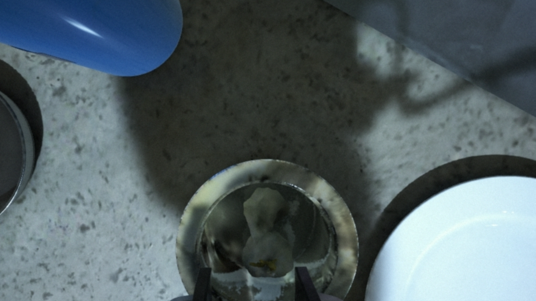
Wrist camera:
Query: Tell me whether the jaws would still fall short of the garlic at pixel (257, 207) once pushed 5 centimeters along their axis.
Result: yes
Query: Is point (64, 98) positioned less than 50 centimeters from the arm's fingertips?
Result: yes
Query: Tell me how to nudge the arm so it's aiming right at the garlic at pixel (257, 207).
Result: 1 centimeter to the right, then 2 centimeters up
Query: In the left-right direction, how far is point (4, 253) from the fingers?
Result: 22 centimeters to the left
